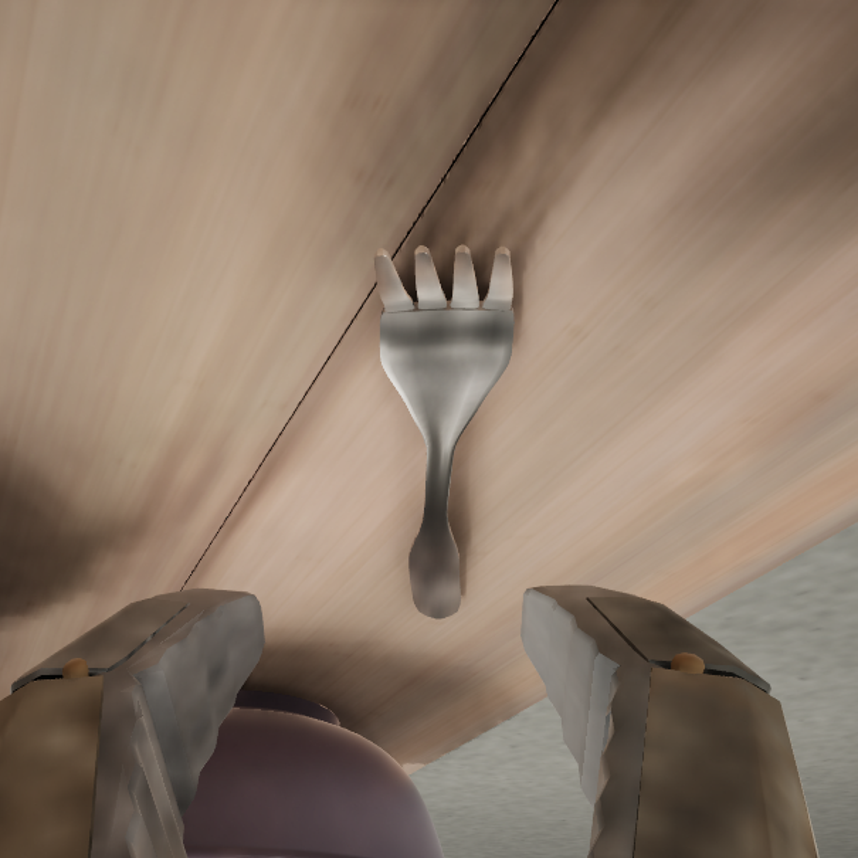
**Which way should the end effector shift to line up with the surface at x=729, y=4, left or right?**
Right.

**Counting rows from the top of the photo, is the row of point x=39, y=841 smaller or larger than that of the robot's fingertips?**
Larger.

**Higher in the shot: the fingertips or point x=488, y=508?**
Point x=488, y=508.

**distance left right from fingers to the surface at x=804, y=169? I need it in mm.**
Right: 63 millimeters.

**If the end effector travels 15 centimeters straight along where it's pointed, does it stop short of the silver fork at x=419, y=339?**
No.

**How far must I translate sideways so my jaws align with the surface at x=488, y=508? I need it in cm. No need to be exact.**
Right: 2 centimeters.

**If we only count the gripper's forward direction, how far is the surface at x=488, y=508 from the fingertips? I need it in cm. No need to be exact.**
9 centimeters.

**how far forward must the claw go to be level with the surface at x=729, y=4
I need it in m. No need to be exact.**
0.04 meters.

